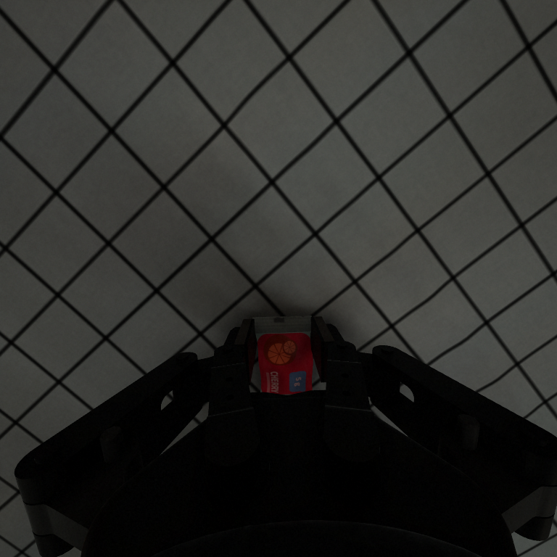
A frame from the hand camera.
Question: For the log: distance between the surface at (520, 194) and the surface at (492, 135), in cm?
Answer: About 3.7 cm

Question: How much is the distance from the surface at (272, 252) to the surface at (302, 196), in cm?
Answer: About 3.6 cm

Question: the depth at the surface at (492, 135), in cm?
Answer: About 13.4 cm

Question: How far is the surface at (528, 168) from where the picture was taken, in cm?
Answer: About 13.8 cm

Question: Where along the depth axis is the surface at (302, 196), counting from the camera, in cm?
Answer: About 14.1 cm

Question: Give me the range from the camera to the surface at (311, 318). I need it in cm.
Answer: About 14.9 cm

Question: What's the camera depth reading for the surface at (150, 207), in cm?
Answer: About 14.1 cm

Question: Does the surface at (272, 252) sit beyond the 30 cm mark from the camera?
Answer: No

